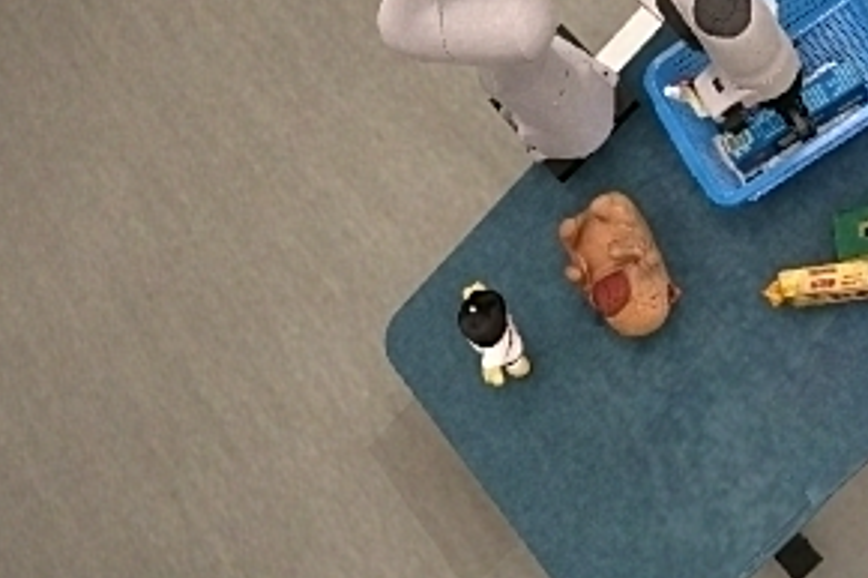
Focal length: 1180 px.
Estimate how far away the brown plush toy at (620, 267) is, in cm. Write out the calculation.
Actual size ~ 20.4 cm
Opposite edges: (580, 213), (661, 324)
Apparent size = sqrt((661 - 580)**2 + (324 - 213)**2) = 137 px
Distance = focal length * actual size / apparent size = 1180 * 20.4 / 137 = 175.7 cm
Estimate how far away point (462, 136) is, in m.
2.896
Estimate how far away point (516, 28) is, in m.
1.472
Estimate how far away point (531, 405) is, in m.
1.800
